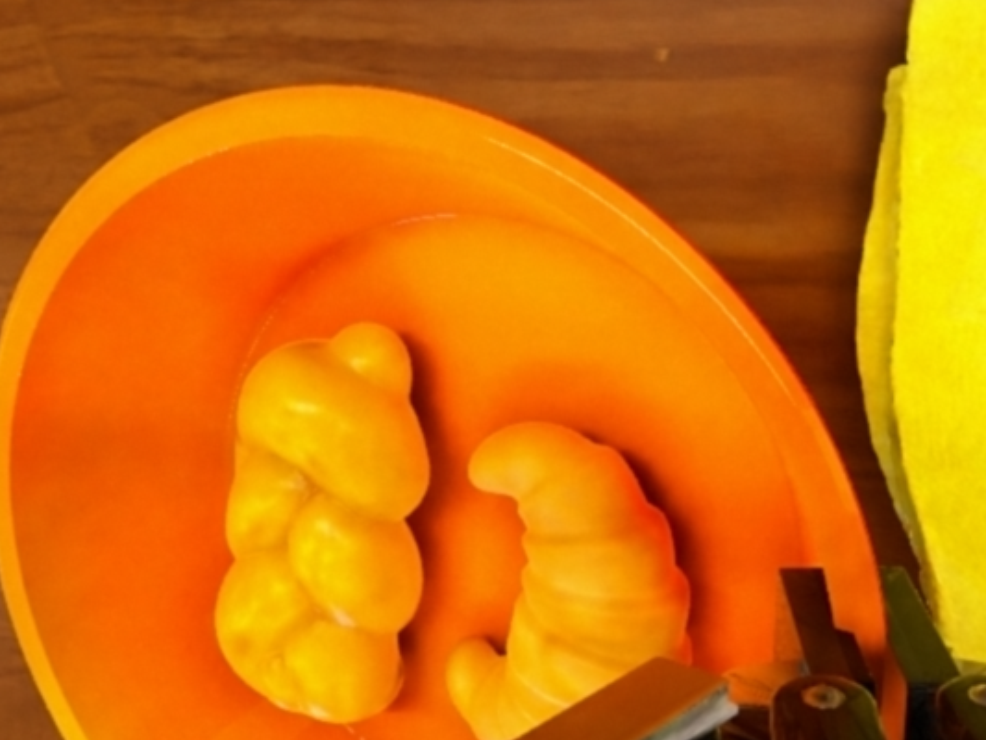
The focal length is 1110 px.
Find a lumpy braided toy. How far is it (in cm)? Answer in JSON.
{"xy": [332, 472], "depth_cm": 19.0}
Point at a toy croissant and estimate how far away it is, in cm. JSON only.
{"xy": [600, 533], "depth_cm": 18.0}
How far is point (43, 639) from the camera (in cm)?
20.6
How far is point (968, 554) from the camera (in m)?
0.205
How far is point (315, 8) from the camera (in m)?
0.247
